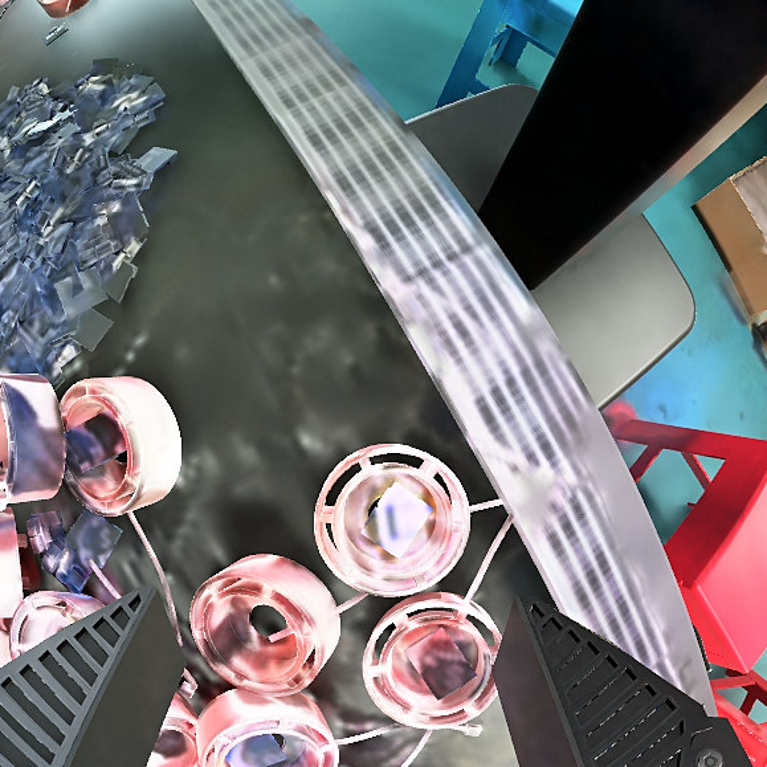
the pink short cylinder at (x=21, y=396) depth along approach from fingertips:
0.058 meters.
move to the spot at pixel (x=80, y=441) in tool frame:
0.106 meters left, then 0.009 meters up, then 0.064 meters forward.
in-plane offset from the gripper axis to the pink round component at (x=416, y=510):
0.025 meters right, then 0.013 meters down.
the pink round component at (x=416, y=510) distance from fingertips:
0.068 meters.
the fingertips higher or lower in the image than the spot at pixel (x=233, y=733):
Higher.
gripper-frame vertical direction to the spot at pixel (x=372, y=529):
Down.
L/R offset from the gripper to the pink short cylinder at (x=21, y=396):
0.128 meters left.
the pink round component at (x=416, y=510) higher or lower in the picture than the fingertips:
Higher.
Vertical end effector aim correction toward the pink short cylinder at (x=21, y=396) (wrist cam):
Up.
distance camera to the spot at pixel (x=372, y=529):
0.147 meters.
